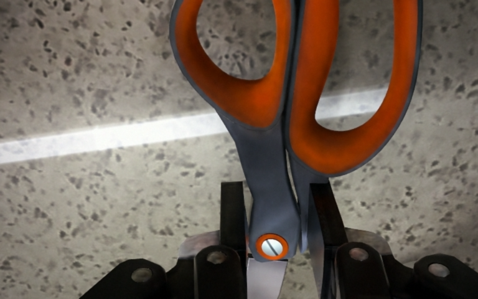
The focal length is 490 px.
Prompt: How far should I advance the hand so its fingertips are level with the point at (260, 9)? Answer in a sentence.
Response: Along the tool axis, the point at (260, 9) sits beyond the tool tip by 0.045 m.

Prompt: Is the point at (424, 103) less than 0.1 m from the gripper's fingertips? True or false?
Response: true

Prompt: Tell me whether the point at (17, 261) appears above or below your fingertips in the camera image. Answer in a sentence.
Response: In the camera image, the point at (17, 261) is below the fingertips.

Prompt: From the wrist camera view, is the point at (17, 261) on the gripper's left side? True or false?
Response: true

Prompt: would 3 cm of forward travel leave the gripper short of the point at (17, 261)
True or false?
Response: true

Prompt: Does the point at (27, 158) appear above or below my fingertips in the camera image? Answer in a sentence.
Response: The point at (27, 158) appears above the fingertips in the camera image.

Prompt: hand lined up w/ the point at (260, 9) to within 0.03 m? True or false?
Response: false

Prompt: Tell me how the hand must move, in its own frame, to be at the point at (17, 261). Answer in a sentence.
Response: It's 0.118 m to the left, 0.058 m down and 0.041 m forward in the gripper's frame.

